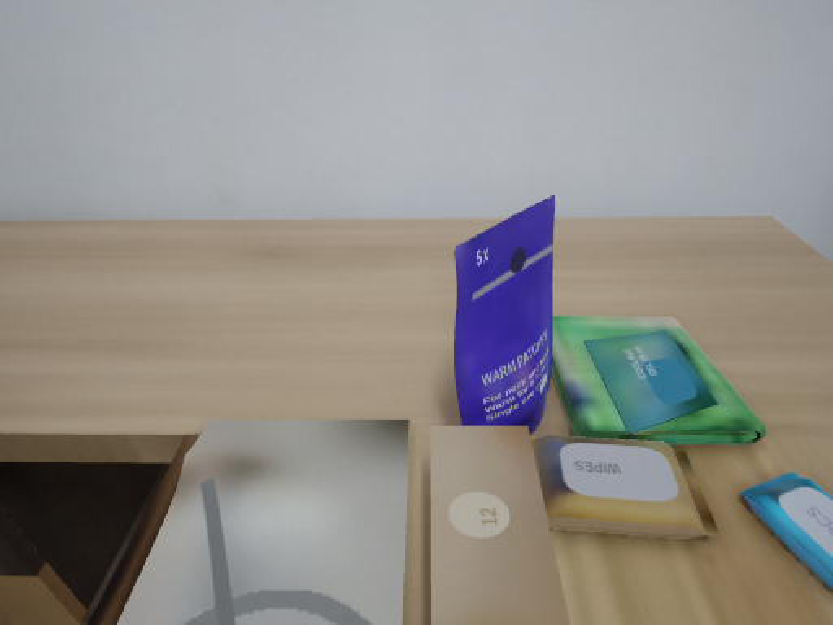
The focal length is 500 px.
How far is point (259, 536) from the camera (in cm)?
35.5
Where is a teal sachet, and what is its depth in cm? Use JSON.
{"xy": [653, 396], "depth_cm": 41.8}
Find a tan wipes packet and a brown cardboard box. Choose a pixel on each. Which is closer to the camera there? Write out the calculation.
Tan wipes packet: at (648, 472), depth ≈ 35.8 cm
Brown cardboard box: at (469, 585), depth ≈ 25.2 cm
Depths: 25.2 < 35.8
Closer to the camera: brown cardboard box
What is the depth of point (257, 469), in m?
0.394
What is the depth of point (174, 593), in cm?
32.3
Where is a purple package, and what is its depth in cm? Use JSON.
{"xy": [493, 257], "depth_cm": 34.2}
